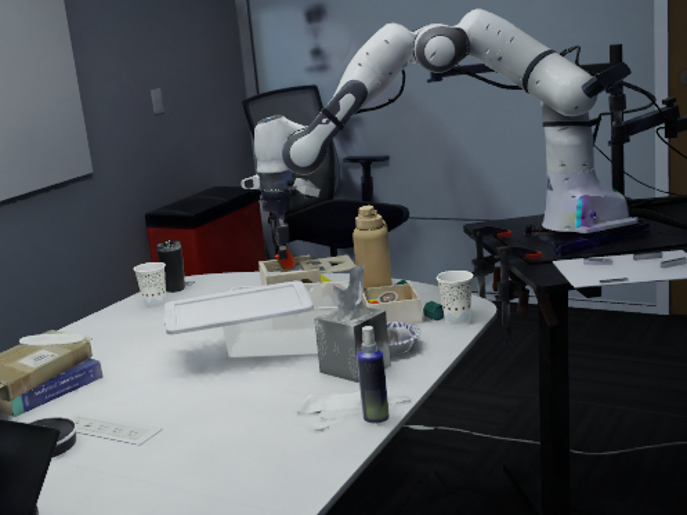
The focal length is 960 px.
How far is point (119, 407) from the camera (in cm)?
204.9
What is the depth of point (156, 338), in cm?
244.6
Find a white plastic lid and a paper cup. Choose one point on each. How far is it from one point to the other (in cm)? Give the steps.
White plastic lid: at (237, 309), depth ~ 222.1 cm
Paper cup: at (456, 287), depth ~ 228.3 cm
Difference in the image plane ~ 52.3 cm
Depth difference = 228.3 - 222.1 = 6.2 cm
Total distance = sqrt(difference in the image plane**2 + depth difference**2) = sqrt(52.3**2 + 6.2**2) = 52.7 cm
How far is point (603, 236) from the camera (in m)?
2.30
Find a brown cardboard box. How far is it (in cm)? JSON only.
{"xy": [2, 374], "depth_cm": 206.7}
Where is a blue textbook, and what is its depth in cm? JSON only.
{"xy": [50, 388], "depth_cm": 212.0}
